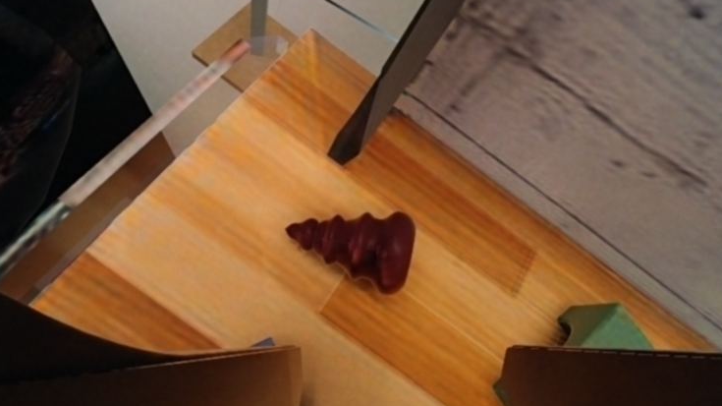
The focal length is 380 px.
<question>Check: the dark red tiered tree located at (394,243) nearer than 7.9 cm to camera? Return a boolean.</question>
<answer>false</answer>
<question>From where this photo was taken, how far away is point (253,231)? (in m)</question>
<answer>0.162 m</answer>
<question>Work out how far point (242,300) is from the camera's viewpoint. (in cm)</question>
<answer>15.3 cm</answer>
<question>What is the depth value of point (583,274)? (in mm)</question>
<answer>201 mm</answer>
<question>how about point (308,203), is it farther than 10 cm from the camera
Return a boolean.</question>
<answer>true</answer>
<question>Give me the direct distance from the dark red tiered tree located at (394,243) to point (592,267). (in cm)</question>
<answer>12.8 cm</answer>
